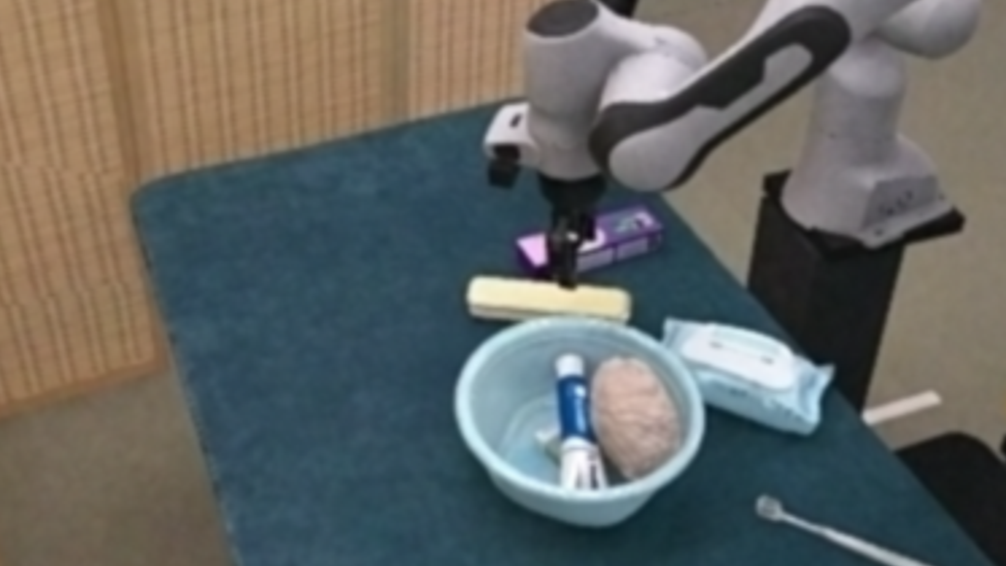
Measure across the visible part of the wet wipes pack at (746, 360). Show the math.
Physical size ≈ 9.3 cm
Opposite edges: (730, 409), (755, 334)
Size in the image = √((755 - 730)² + (409 - 334)²) = 79 px
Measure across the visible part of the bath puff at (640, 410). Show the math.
Physical size ≈ 8.8 cm
Opposite edges: (596, 437), (668, 394)
Size in the image = √((668 - 596)² + (437 - 394)²) = 84 px
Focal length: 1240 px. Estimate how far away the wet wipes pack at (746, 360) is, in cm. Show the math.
Distance = focal length × physical size / size in the image = 1240 × 9.3 / 79 = 146.0 cm
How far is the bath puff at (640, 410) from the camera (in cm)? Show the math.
Distance = focal length × physical size / size in the image = 1240 × 8.8 / 84 = 129.9 cm
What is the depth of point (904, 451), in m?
2.12
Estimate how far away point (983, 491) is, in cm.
205.2
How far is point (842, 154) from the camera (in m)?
1.58
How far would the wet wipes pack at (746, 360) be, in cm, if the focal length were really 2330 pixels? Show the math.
Distance = focal length × physical size / size in the image = 2330 × 9.3 / 79 = 274.3 cm
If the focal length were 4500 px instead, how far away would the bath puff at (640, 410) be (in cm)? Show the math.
Distance = focal length × physical size / size in the image = 4500 × 8.8 / 84 = 471.4 cm
